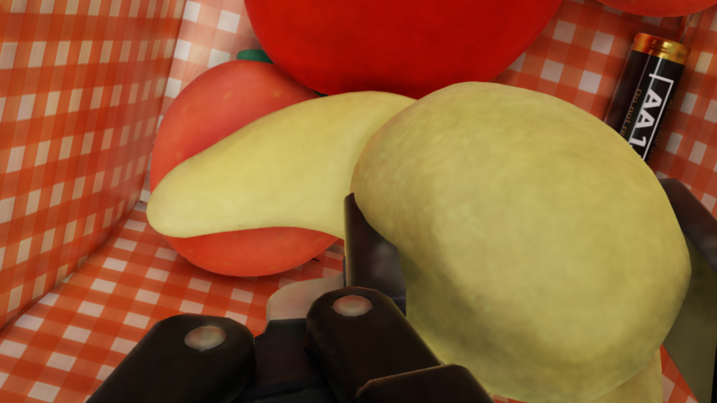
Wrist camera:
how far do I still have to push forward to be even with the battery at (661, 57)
About 3.4 in along the axis.
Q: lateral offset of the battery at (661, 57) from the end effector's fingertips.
2.1 in right.
